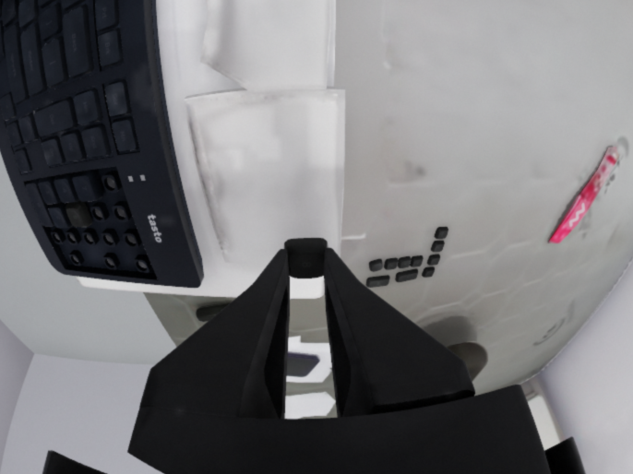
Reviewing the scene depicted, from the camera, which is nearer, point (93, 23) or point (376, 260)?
point (93, 23)

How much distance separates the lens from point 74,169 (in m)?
0.119

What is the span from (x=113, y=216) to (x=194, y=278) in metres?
0.063

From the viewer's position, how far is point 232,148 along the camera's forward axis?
124 mm

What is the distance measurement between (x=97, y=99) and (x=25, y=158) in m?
0.082

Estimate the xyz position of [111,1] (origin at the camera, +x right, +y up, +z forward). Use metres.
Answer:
(-0.086, 0.100, 0.072)

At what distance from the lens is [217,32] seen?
9.3 centimetres

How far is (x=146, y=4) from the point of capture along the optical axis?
0.077m

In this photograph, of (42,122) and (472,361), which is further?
(472,361)

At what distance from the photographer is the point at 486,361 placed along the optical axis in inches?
21.36

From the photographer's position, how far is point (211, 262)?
17.3cm

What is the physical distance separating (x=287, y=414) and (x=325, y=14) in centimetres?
87.0

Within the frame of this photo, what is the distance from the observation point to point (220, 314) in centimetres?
6.4

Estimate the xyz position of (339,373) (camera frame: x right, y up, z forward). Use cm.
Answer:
(0.8, -4.6, 9.1)

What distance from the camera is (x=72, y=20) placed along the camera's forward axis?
72mm

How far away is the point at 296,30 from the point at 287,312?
0.355 feet

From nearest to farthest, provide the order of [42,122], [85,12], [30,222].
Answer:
[85,12]
[42,122]
[30,222]

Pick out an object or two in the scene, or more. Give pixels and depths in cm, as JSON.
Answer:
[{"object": "red wrapper", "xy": [574, 213], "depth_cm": 38.8}, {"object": "black keycap", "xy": [302, 254], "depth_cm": 11.1}, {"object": "black keyboard", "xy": [56, 119], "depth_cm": 10.0}]
